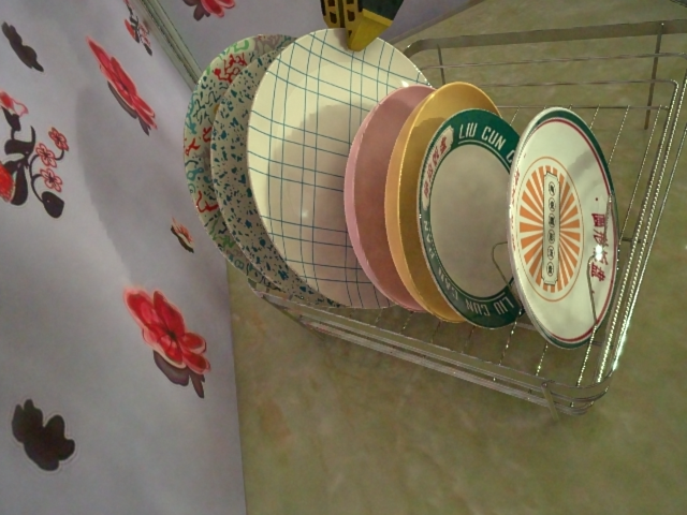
As the crow flies, the spot at [286, 484] to the wire dish rack located at [508, 372] is 0.23 metres.
Of the spot at [189, 399] and the wire dish rack located at [508, 372], nearest the camera position is the wire dish rack located at [508, 372].
Straight-line distance, the spot at [189, 399] to the spot at [526, 176]: 0.33 metres.
Looking through the camera, the spot at [526, 176] is about 0.35 metres away.
The distance between the lens and the spot at [315, 202] is 0.41 metres.
In this image, the depth of the spot at [441, 119] is roughly 0.41 metres.
Along the camera's viewing axis, the spot at [48, 101] is 0.42 metres out.
